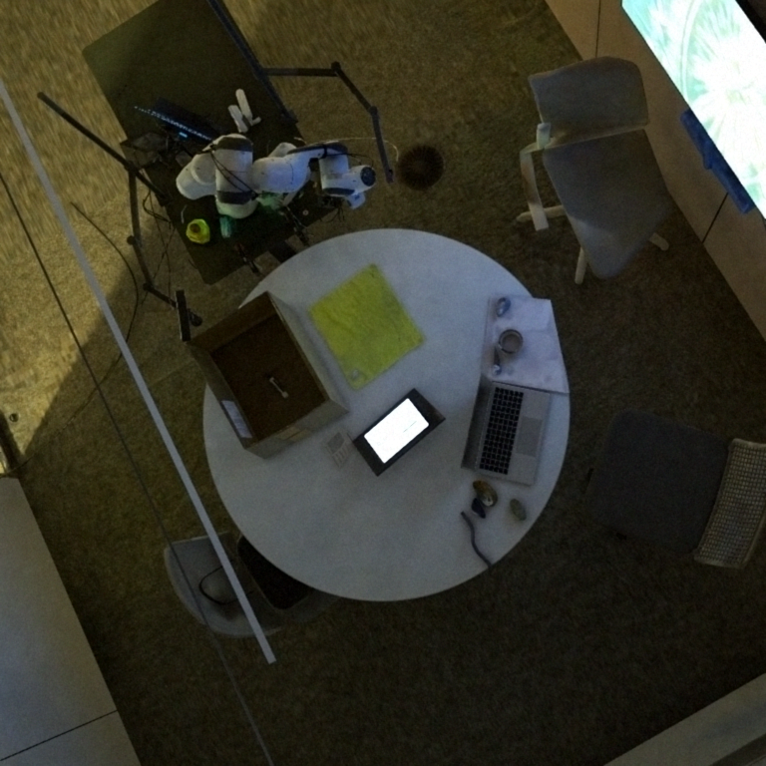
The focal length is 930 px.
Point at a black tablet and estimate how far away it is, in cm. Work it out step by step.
Pixel: (407, 426)
Edges: (364, 459), (430, 403)
Size in pixels = sqrt((430 - 364)^2 + (459 - 403)^2) = 87 px
Actual size: about 31.0 cm
Depth = focal length * actual size / size in pixels = 930 * 31.0 / 87 = 331.4 cm
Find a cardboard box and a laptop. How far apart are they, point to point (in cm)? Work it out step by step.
Cardboard box: pixel (263, 415), depth: about 347.9 cm
Laptop: pixel (502, 451), depth: about 328.8 cm
Difference in the image plane: about 87.4 cm
Depth difference = 347.9 - 328.8 = 19.1 cm
Distance = sqrt(difference in the image plane^2 + depth difference^2) = sqrt(87.4^2 + 19.1^2) = 89.5 cm
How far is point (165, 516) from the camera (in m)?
4.26
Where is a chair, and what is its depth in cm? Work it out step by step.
Pixel: (699, 514)
Edges: (662, 548), (695, 429)
Size in pixels = sqrt((695 - 662)^2 + (548 - 429)^2) = 123 px
Actual size: about 45.5 cm
Depth = focal length * actual size / size in pixels = 930 * 45.5 / 123 = 344.0 cm
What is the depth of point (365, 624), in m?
4.02
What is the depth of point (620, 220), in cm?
358.6
